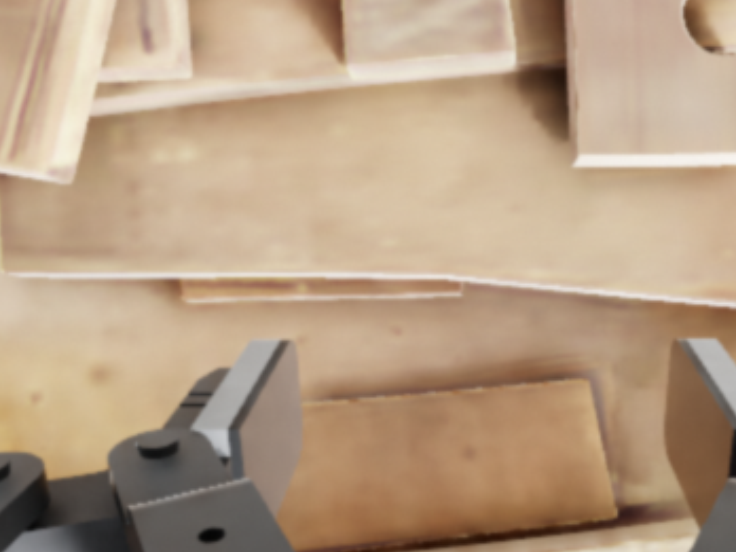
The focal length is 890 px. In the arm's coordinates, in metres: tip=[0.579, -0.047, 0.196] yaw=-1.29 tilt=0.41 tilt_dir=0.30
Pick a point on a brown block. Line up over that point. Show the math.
Brown block: pixel (436, 485)
Spot straight below the gripper: (481, 387)
Error right in the image ≈ -0.012 m
Error up in the image ≈ -0.027 m
Image right, in the arm's axes = (cos(yaw), sin(yaw)) = (cos(-1.29), sin(-1.29)) = (0.277, -0.961)
Image up, in the arm's axes = (-sin(yaw), cos(yaw)) = (0.961, 0.277)
Move = error right × image right + error up × image up = -0.012 × (0.277, -0.961) + (-0.027) × (0.961, 0.277) = (-0.029, 0.004) m
Target = tip + move = (0.579, -0.047) + (-0.029, 0.004) = (0.550, -0.043) m
Length of the move = √((-0.029)² + 0.004²) = 0.029 m
Already lined up (within 0.02 m)? 0.029 ≥ 0.02, so no
